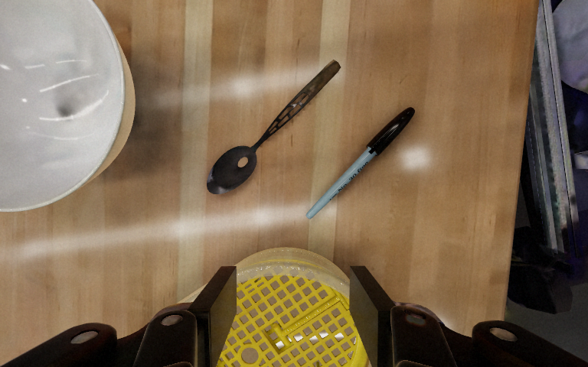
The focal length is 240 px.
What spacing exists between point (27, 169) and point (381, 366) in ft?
0.956

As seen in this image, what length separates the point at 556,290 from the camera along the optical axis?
1.153 ft

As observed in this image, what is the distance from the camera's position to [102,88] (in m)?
0.224

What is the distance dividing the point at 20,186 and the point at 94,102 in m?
0.093

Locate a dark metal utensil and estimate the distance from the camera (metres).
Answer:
(227,173), 0.234 metres

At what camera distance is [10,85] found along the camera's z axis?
0.208 m

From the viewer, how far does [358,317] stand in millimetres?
91

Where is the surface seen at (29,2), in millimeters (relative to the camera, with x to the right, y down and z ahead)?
(-203, -139, 181)

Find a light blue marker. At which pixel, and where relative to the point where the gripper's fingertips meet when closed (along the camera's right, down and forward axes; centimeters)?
(341, 181), offset (4.6, -4.9, 11.5)

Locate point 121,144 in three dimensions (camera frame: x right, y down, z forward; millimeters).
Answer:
(-129, -30, 177)

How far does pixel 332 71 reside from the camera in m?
0.228

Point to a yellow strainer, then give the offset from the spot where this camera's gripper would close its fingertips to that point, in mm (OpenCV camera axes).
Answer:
(341, 302), offset (45, 66, 114)

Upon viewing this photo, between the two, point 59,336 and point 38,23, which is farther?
point 38,23

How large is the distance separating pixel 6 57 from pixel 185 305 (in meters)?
0.283

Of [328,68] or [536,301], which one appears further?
[536,301]

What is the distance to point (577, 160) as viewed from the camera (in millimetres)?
328

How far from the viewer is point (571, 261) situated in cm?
36.0

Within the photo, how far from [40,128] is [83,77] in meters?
0.061

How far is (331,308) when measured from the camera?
223 millimetres

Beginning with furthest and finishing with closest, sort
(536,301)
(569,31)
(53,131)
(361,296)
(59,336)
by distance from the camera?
1. (536,301)
2. (569,31)
3. (53,131)
4. (361,296)
5. (59,336)
